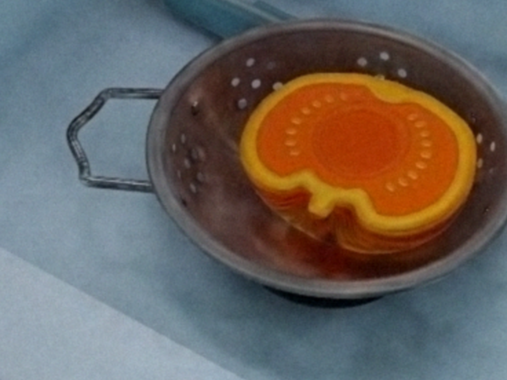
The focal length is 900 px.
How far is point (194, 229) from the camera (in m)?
0.219
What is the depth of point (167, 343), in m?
0.178
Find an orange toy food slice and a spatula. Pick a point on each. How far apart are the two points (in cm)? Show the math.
Orange toy food slice: at (339, 132), depth ≈ 24.1 cm
Spatula: at (240, 7), depth ≈ 31.2 cm
Gap across the image ≈ 5.3 cm
Depth gap = 31.2 - 24.1 = 7.1 cm
Straight-line distance = √(gap across the image² + depth gap²) = √(5.3² + 7.1²) = 8.9 cm
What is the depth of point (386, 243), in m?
0.226
